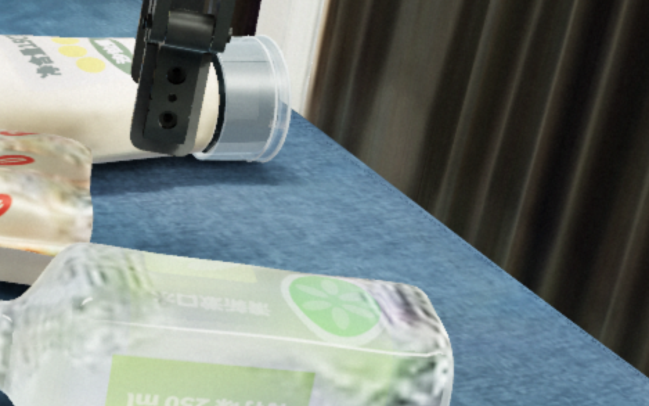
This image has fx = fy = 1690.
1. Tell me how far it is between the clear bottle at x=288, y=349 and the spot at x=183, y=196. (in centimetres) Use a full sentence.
distance from the clear bottle at x=288, y=349 to the spot at x=183, y=196 is roughly 22.1 centimeters
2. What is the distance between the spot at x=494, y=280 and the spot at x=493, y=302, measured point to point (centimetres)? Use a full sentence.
Taking depth into account, the spot at x=494, y=280 and the spot at x=493, y=302 are 2.2 centimeters apart.
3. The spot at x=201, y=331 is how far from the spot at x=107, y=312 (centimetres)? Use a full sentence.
Taking depth into account, the spot at x=107, y=312 and the spot at x=201, y=331 are 2.8 centimeters apart.
